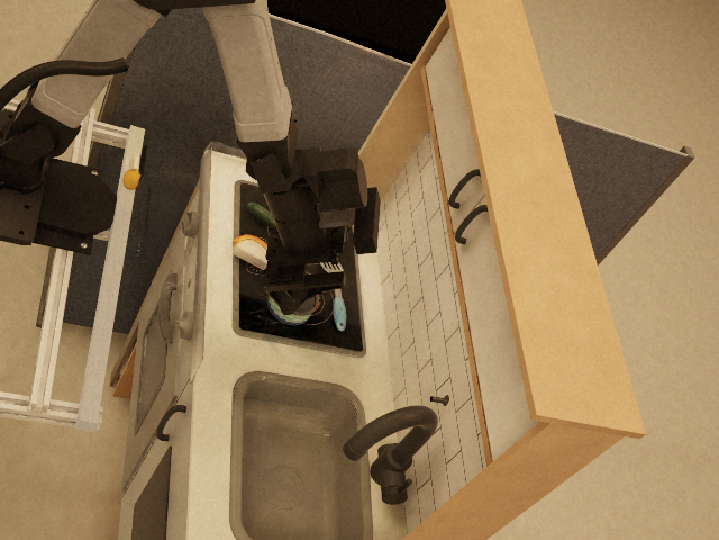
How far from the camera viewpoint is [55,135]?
3.382 feet

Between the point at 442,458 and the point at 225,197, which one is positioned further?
the point at 225,197

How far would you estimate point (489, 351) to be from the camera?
0.939 m

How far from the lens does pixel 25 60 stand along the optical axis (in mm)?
2304

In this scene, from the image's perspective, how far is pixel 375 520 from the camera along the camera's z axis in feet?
3.754

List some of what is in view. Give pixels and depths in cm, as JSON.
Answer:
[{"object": "oven door", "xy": [162, 302], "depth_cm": 138.9}, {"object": "tap lever", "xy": [391, 498], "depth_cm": 113.8}, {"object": "spatula", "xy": [339, 320], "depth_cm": 129.7}]

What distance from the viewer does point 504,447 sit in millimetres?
876

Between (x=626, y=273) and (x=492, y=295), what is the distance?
1993 millimetres

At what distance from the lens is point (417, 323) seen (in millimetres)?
1250

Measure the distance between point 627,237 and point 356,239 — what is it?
79.73 inches

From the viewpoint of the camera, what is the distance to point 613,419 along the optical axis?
2.606 feet

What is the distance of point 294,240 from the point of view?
1142mm

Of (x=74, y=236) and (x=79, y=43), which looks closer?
(x=79, y=43)

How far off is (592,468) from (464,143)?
1435 mm

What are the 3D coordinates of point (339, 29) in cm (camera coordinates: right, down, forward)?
(-3.2, -38.8, 150.3)

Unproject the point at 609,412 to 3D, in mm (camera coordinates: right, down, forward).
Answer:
(215, 122, 797)

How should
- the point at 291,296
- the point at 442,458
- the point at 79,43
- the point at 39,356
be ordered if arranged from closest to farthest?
the point at 79,43, the point at 39,356, the point at 442,458, the point at 291,296

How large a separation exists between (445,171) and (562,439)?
410 mm
